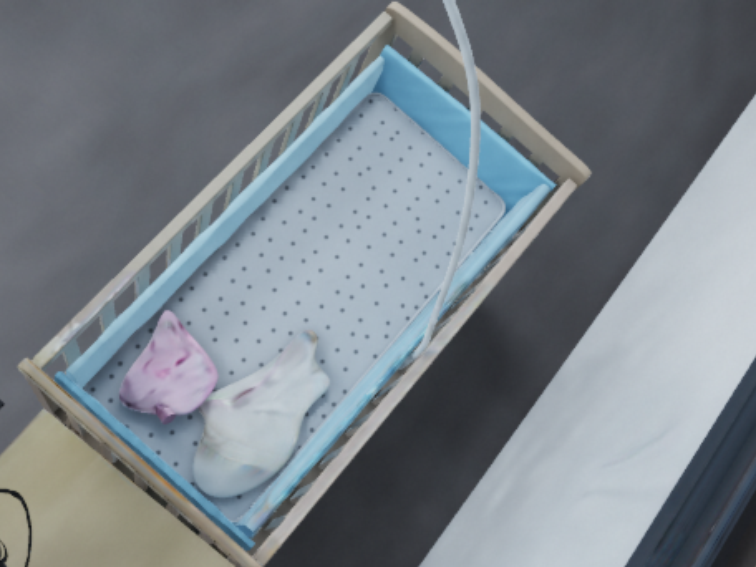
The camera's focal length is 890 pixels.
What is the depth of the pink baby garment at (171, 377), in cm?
170.7
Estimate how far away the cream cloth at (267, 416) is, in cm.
170.9
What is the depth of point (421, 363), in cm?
166.2
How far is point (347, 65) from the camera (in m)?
1.791
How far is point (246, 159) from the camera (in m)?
1.696
